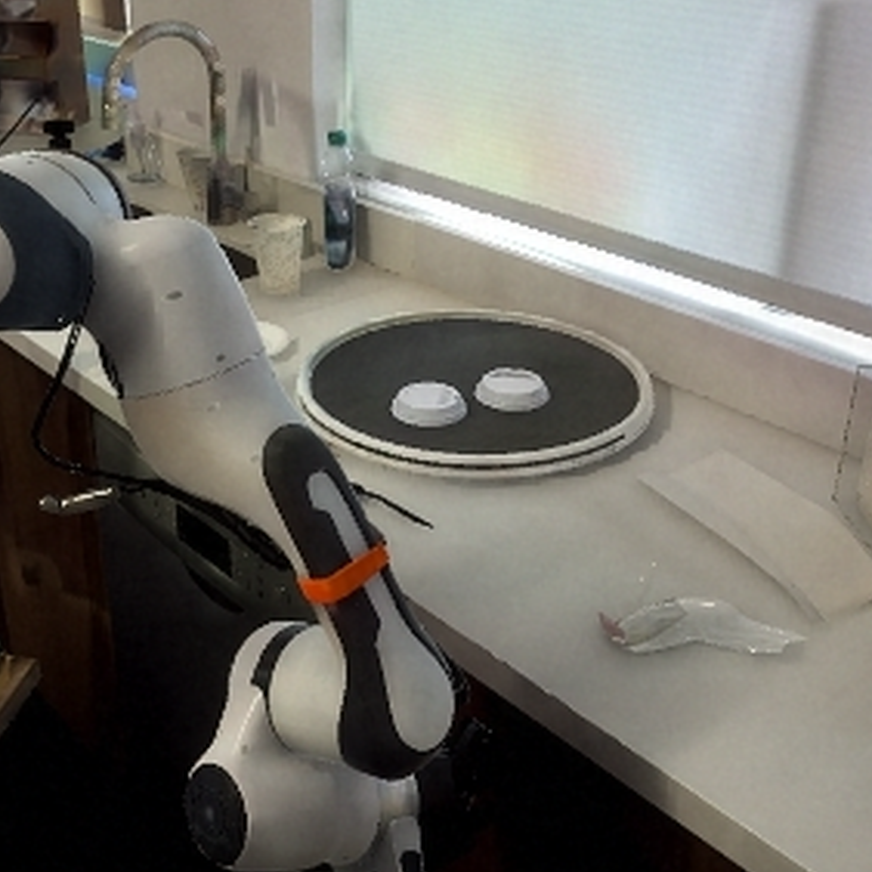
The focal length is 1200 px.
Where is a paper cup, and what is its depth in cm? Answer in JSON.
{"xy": [270, 258], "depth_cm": 187.3}
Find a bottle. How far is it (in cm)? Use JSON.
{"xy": [344, 227], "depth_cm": 197.2}
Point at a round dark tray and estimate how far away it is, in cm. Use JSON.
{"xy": [582, 391], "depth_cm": 152.1}
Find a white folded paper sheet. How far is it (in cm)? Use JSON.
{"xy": [709, 493], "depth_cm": 133.6}
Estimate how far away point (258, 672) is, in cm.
88.0
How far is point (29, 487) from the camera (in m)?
1.955
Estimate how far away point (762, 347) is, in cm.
146.8
